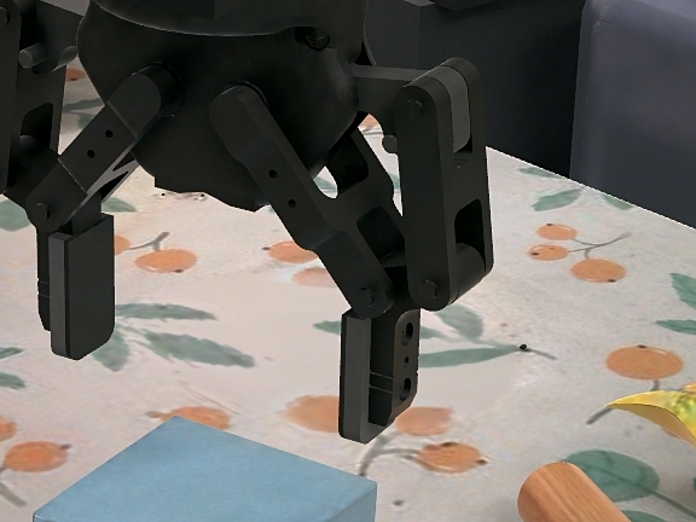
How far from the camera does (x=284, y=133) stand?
69.5cm

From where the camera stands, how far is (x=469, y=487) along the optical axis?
91.3 centimetres

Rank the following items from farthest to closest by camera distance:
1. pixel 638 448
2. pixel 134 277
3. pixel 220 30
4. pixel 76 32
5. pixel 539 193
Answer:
pixel 539 193
pixel 134 277
pixel 638 448
pixel 76 32
pixel 220 30

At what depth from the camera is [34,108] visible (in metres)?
0.745

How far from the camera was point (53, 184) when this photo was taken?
73.7 cm

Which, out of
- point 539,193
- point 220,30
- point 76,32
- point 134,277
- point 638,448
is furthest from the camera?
point 539,193

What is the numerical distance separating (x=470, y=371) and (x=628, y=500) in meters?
0.104

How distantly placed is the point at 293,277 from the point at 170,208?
8.0 cm

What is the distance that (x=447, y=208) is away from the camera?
2.227 ft

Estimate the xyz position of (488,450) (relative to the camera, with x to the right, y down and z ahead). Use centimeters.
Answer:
(4.8, 6.5, 93.8)

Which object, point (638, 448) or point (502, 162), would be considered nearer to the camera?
point (638, 448)

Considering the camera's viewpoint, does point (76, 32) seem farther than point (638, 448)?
No

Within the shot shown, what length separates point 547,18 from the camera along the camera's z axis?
1.436 m

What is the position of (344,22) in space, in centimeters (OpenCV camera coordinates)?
(-0.1, -5.9, 68.2)

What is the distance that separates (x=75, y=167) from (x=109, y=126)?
0.018m

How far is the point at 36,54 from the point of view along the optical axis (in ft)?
2.389

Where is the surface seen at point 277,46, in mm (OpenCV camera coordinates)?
(-18, -54, 686)

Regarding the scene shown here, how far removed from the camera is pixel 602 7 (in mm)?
1335

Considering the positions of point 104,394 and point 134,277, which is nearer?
point 104,394

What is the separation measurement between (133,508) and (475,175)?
0.141 meters

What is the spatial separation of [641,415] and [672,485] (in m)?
0.031

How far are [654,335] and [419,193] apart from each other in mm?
363

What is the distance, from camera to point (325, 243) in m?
0.698
